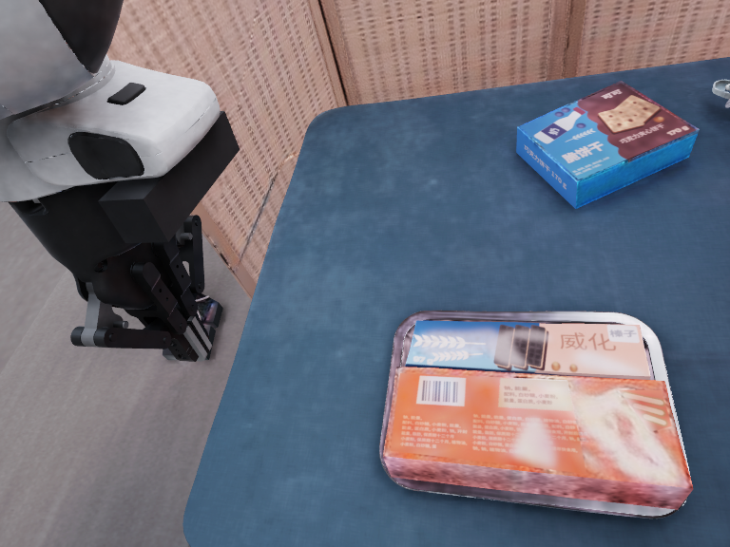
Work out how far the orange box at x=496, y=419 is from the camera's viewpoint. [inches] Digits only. 15.5
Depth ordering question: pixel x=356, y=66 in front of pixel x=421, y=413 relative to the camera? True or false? False.
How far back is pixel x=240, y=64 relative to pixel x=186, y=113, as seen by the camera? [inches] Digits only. 27.2
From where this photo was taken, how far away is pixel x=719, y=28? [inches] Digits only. 37.3
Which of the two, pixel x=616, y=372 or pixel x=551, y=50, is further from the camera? pixel x=551, y=50
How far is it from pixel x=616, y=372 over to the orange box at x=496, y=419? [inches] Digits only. 4.4
